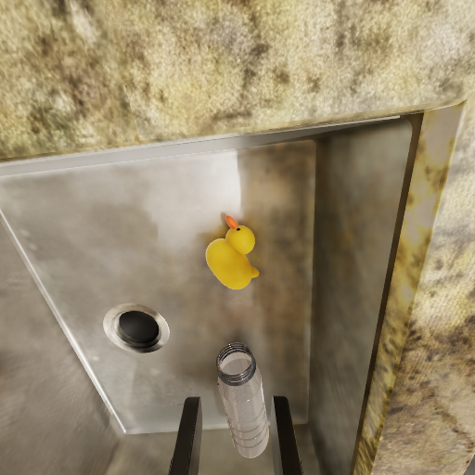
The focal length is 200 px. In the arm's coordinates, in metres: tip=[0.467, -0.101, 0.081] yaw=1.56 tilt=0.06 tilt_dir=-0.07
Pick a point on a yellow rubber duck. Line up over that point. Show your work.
Yellow rubber duck: pixel (220, 255)
Going straight down, the gripper lands at: (237, 261)
Offset right in the image ≈ -0.019 m
Offset up in the image ≈ 0.007 m
Image right, in the arm's axes = (cos(yaw), sin(yaw)) = (cos(1.56), sin(1.56)) = (0.011, 1.000)
Image up, in the arm's axes = (-sin(yaw), cos(yaw)) = (-1.000, 0.011)
Move = offset right × image right + offset up × image up = -0.019 × (0.011, 1.000) + 0.007 × (-1.000, 0.011) = (-0.007, -0.019) m
Target = tip + move = (0.467, -0.101) + (-0.007, -0.019) = (0.460, -0.120) m
Length of the move = √((-0.007)² + (-0.019)²) = 0.02025 m
Lined up to begin with (within 0.02 m)? 0.02025 ≥ 0.02, so no
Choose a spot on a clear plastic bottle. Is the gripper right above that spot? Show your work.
Clear plastic bottle: pixel (242, 366)
Going straight down, the gripper lands at: (237, 261)
Offset right in the image ≈ 0.008 m
Offset up in the image ≈ -0.236 m
Image right, in the arm's axes = (cos(yaw), sin(yaw)) = (cos(1.56), sin(1.56)) = (0.011, 1.000)
Image up, in the arm's axes = (-sin(yaw), cos(yaw)) = (-1.000, 0.011)
Move = offset right × image right + offset up × image up = 0.008 × (0.011, 1.000) + (-0.236) × (-1.000, 0.011) = (0.236, 0.005) m
Target = tip + move = (0.467, -0.101) + (0.236, 0.005) = (0.703, -0.096) m
Length of the move = √(0.236² + 0.005²) = 0.236 m
Lined up (within 0.02 m)? 0.236 ≥ 0.02, so no
